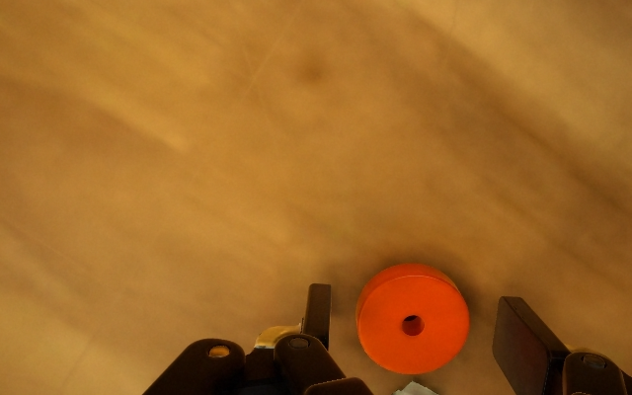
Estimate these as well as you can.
**vertical distance from gripper axis to the surface at (465,345) (end-effector frame)? Tell me briefly.**
Jog 1.5 cm down.

**How far away from the viewer does the surface at (465,345) sit? Tell me briefly.**
Around 17.6 cm.

**What is the lateral distance, with direction, from the gripper tips to the surface at (465,345)? Tell me briefly.**
2.1 cm right, roughly.

